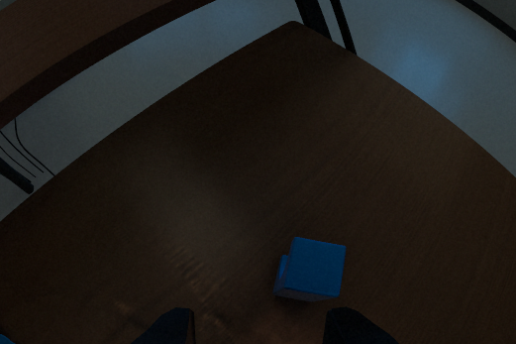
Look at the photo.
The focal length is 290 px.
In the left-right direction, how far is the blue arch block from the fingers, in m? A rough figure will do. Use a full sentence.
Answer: Centering the tool tip on the blue arch block calls for a sideways translation of 0.02 meters right.
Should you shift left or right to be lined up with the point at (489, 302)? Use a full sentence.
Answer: With respect to the fingers, the point at (489, 302) is located on the right.
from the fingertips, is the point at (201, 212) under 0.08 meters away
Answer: nope
